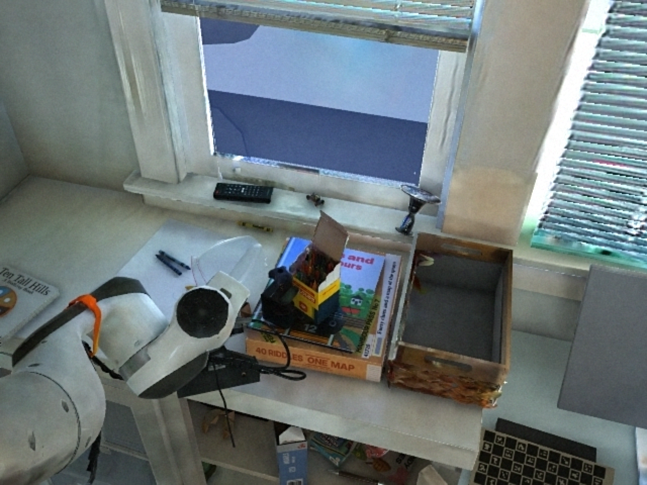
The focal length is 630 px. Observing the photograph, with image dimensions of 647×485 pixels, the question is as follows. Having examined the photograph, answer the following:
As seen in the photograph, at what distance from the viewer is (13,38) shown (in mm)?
1323

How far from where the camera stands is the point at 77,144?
1473mm

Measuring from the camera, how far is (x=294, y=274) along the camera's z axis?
44.77 inches

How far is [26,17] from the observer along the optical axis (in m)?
1.280

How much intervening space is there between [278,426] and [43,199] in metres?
0.790

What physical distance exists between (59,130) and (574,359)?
1217mm

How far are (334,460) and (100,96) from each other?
0.954 m

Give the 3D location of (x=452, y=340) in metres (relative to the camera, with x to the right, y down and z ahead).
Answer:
(0.244, 0.185, 1.188)

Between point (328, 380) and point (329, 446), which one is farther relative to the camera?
point (329, 446)

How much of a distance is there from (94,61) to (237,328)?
0.657 metres

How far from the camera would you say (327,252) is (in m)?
1.102

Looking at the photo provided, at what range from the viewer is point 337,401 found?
42.94 inches

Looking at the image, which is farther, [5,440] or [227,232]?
[227,232]

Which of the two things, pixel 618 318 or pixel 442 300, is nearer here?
pixel 618 318

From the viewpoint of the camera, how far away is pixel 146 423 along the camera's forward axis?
129.1 centimetres

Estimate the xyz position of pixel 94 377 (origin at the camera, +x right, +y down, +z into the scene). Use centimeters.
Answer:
(-24.8, 14.6, 67.9)

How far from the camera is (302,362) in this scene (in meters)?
1.132
